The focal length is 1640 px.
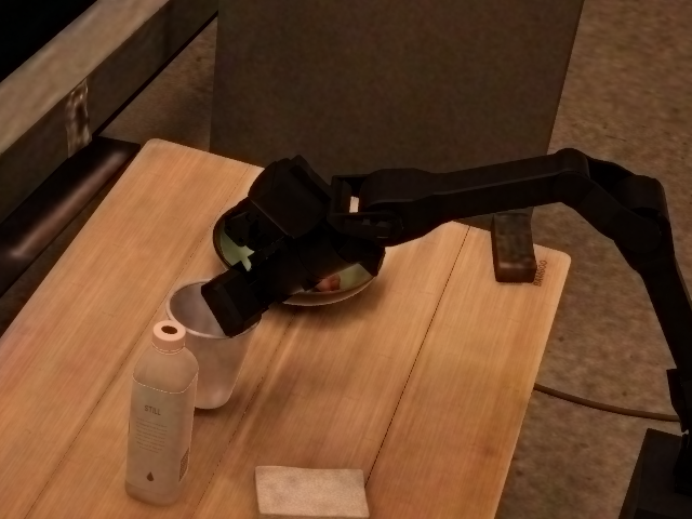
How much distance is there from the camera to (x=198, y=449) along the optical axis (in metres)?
1.758

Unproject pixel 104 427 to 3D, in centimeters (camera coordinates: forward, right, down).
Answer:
(176.5, -26.1, 18.1)

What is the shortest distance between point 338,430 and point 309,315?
0.207 metres

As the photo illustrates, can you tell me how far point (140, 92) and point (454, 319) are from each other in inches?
55.08

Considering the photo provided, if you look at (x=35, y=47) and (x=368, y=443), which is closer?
(x=368, y=443)

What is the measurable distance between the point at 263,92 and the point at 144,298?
2.323ft

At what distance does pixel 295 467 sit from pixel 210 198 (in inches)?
20.99

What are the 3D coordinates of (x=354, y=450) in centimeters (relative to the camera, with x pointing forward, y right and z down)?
(179.1, 0.9, 20.9)

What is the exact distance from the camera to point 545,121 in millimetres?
2444

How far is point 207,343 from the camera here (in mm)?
1709

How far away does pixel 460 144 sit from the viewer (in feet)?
8.232

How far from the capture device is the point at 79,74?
242.4 centimetres

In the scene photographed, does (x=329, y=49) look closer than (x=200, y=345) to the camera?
No

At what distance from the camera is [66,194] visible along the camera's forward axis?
289.7 centimetres

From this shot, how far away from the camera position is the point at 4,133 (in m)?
2.262

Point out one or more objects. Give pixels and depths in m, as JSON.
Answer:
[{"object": "dark oblong block", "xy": [514, 266], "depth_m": 2.075}, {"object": "bottle", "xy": [161, 452], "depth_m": 1.630}]

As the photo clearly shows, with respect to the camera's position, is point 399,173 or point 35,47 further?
point 35,47

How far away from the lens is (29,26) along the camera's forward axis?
8.711 ft
